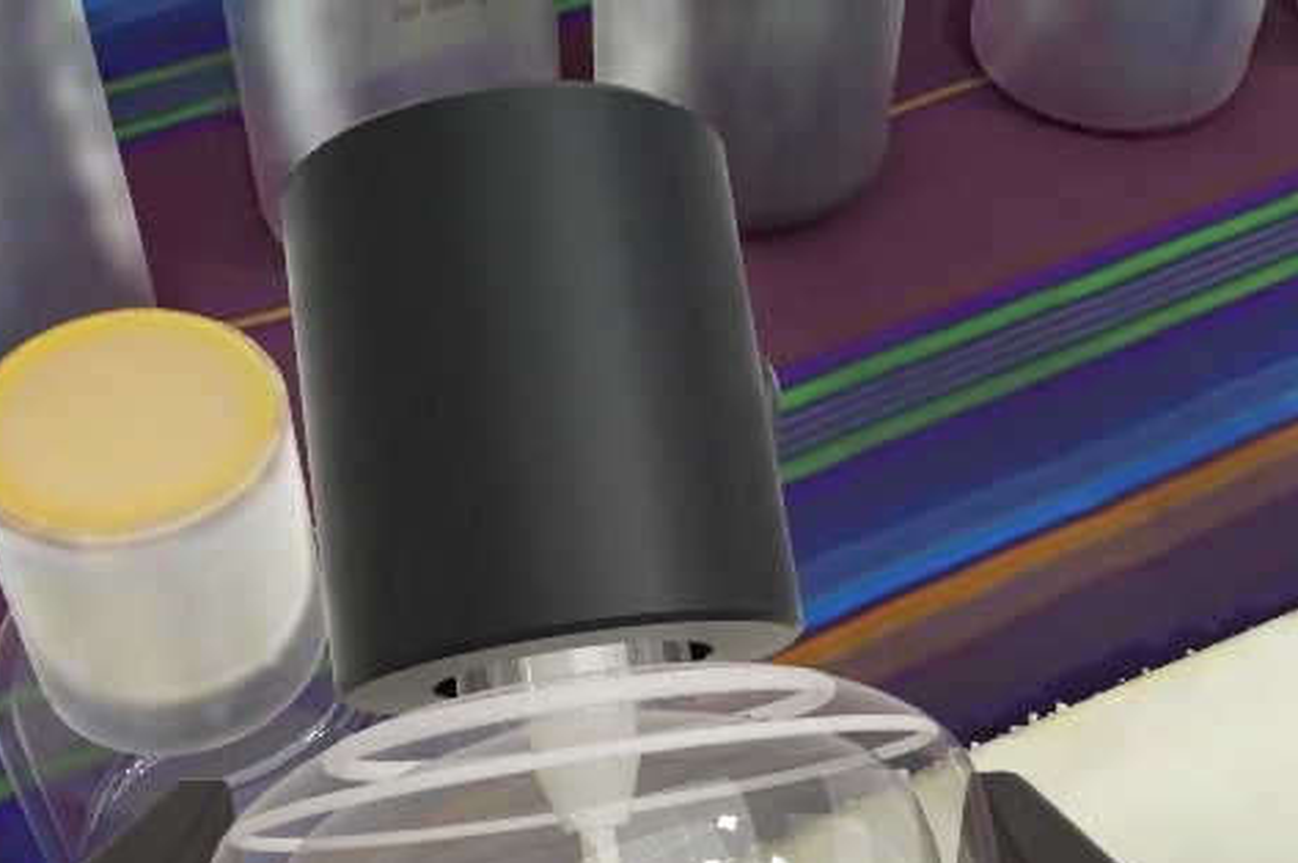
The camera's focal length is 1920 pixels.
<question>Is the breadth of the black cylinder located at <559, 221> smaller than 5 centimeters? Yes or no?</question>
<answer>Yes</answer>
